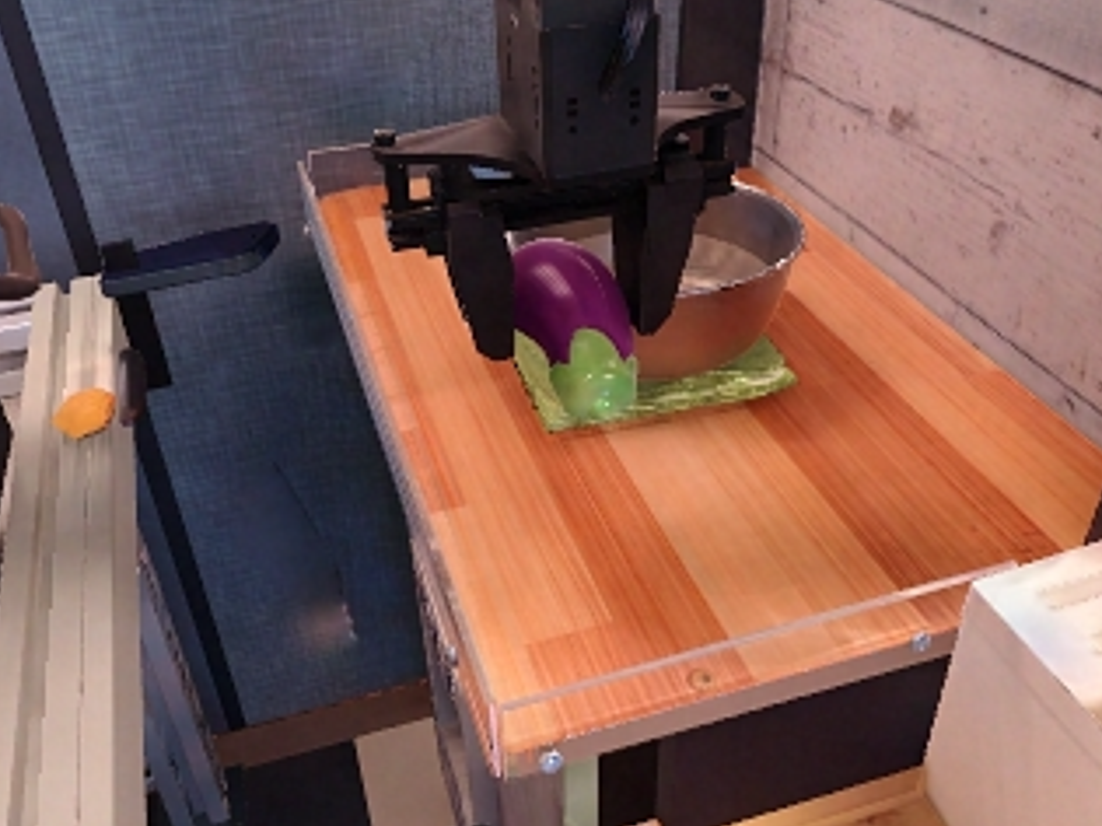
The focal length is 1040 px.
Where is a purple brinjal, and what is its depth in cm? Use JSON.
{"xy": [603, 358], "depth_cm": 28.0}
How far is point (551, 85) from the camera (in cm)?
23.5
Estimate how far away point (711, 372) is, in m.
0.415
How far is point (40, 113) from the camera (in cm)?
57.6
